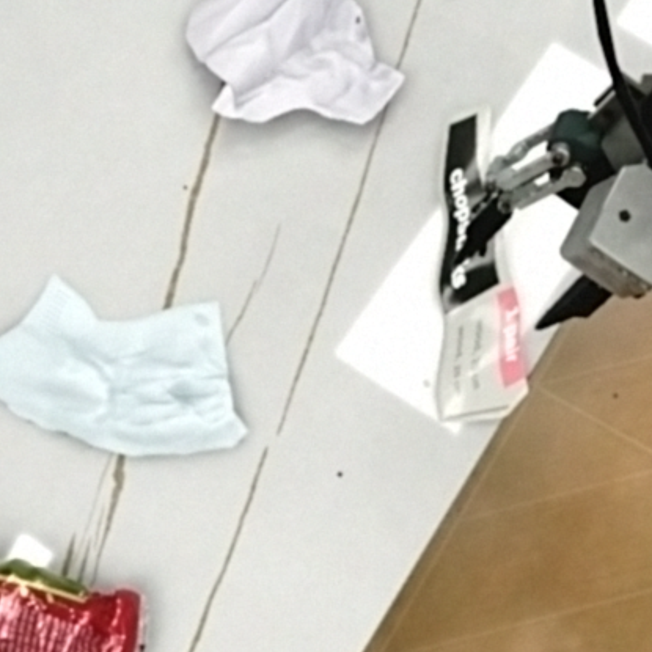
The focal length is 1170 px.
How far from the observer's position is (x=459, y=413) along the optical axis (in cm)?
70.9

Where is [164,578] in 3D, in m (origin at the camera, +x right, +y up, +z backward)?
(-0.098, -0.154, -0.707)

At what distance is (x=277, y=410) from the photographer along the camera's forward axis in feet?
2.378

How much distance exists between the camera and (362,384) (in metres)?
0.724

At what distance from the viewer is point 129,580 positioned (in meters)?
0.708

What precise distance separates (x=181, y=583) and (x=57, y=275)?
0.701ft

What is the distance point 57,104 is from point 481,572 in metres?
0.870

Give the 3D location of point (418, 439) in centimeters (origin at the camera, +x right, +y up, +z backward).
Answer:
(5.7, -7.0, -71.4)

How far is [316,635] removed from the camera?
0.692m

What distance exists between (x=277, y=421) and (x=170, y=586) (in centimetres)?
11.9

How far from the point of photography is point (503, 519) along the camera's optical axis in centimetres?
144.0

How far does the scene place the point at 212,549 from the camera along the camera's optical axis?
70.8cm

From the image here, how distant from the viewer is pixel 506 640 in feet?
4.618
